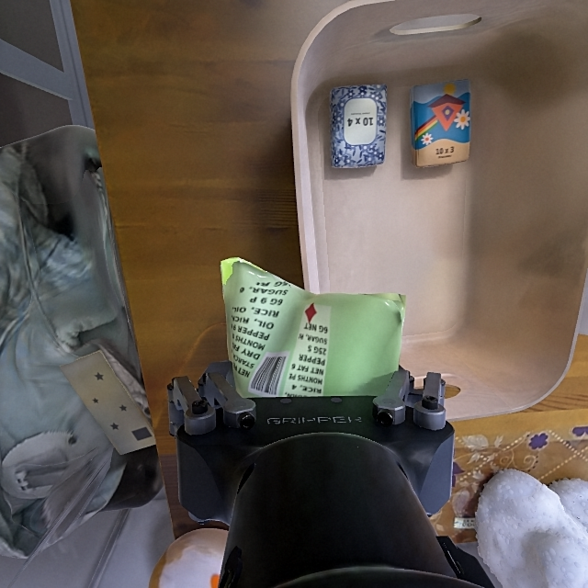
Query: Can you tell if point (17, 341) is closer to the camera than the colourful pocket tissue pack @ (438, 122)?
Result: No.
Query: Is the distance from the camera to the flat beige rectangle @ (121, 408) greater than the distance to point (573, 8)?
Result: Yes.
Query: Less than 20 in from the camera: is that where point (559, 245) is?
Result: Yes.
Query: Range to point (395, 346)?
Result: 14.4 cm.
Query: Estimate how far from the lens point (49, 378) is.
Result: 44.3 cm.
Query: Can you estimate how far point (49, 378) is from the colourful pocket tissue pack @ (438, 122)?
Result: 53.1 cm.
